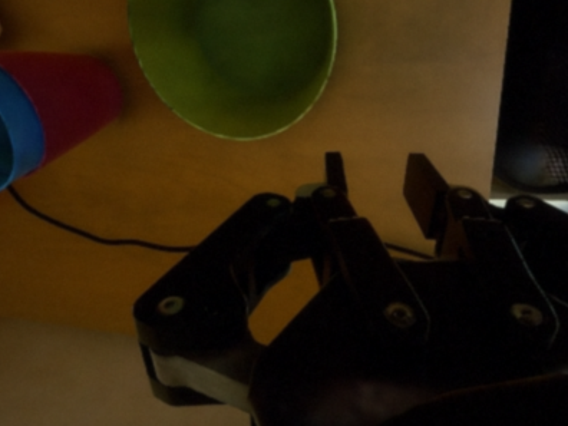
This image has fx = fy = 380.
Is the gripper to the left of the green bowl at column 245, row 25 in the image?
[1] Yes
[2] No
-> [2]
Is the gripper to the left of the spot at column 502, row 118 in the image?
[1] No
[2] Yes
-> [2]
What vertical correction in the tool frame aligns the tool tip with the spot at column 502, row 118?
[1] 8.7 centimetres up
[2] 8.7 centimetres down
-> [2]
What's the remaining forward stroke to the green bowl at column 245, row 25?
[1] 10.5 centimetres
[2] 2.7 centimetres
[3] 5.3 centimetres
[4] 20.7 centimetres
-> [1]
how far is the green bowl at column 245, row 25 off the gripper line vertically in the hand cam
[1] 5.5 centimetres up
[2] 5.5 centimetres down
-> [1]
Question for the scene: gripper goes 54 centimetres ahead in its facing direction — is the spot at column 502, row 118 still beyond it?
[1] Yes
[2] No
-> [2]
